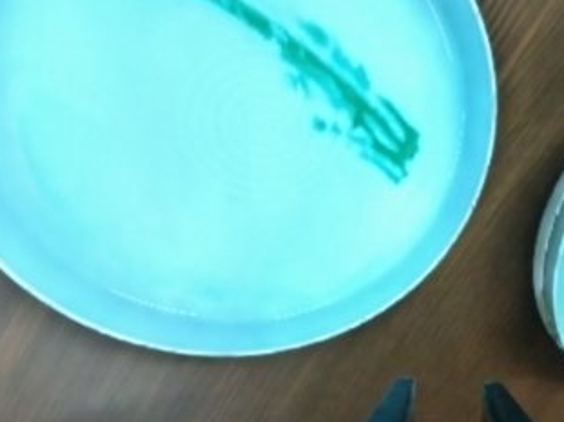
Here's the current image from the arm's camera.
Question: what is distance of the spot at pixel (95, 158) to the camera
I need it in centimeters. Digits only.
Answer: 19.5

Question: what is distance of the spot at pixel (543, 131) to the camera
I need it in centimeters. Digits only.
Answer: 21.1

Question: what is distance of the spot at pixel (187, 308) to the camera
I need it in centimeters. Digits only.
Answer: 21.6

